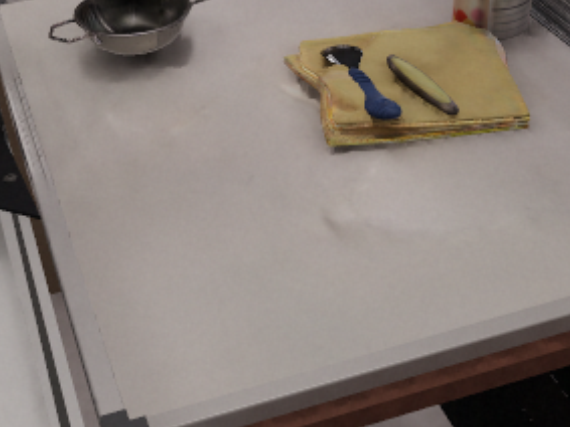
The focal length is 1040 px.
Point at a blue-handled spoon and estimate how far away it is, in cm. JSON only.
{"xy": [373, 105], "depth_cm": 74.5}
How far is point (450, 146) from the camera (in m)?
0.743
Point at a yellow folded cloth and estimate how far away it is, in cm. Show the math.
Location: (490, 89)
Edges: (320, 94), (509, 72)
Span in pixels = sqrt((509 - 320)^2 + (94 - 72)^2) = 190 px
Physical span ≈ 14.7 cm
Depth = focal length * physical span / span in pixels = 1040 * 14.7 / 190 = 80.5 cm
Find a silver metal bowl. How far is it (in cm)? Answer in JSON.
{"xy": [107, 17], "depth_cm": 90.8}
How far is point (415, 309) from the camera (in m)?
0.615
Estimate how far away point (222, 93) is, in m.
0.826
